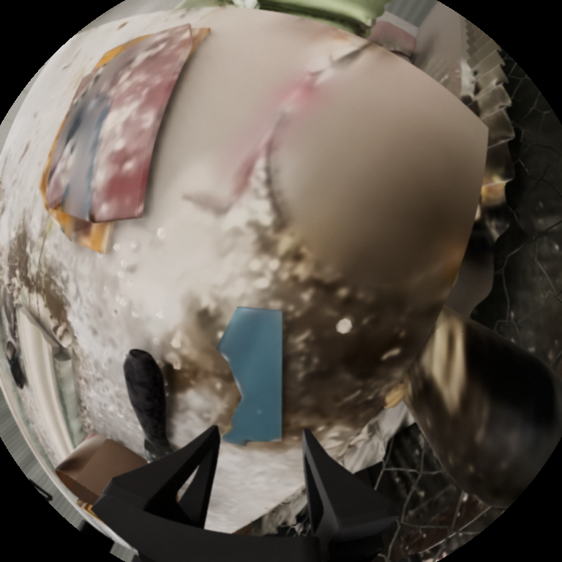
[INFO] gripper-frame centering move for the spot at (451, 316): right: 0.145 m / up: 0.059 m
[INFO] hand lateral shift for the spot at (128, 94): left: 0.097 m
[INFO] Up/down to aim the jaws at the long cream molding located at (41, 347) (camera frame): up
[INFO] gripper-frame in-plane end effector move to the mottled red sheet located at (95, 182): left: 0.113 m / up: 0.157 m
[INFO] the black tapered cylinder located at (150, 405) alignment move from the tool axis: left: 0.076 m / up: 0.007 m
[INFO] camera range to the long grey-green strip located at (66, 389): 0.130 m
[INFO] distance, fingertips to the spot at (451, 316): 0.160 m
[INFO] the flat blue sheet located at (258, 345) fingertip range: 0.056 m
